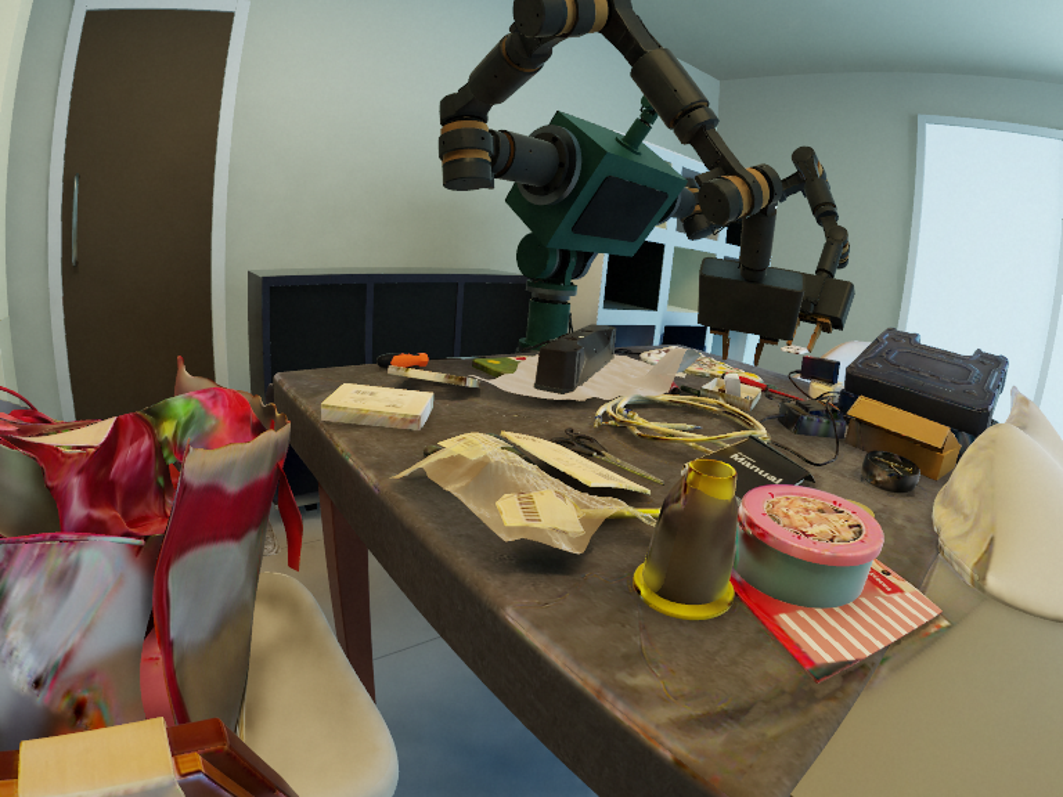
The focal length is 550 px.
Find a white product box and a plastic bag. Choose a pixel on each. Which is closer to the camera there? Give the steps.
White product box: at (348, 401), depth ~ 56.9 cm
Plastic bag: at (522, 494), depth ~ 36.4 cm
Comparison: 36.4 < 56.9
Closer to the camera: plastic bag
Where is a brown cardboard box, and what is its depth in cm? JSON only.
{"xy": [868, 413], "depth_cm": 61.2}
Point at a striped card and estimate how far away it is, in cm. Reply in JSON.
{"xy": [892, 598], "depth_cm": 31.2}
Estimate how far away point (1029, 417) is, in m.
0.45
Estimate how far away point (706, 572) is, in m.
0.30
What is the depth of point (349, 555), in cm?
77.9
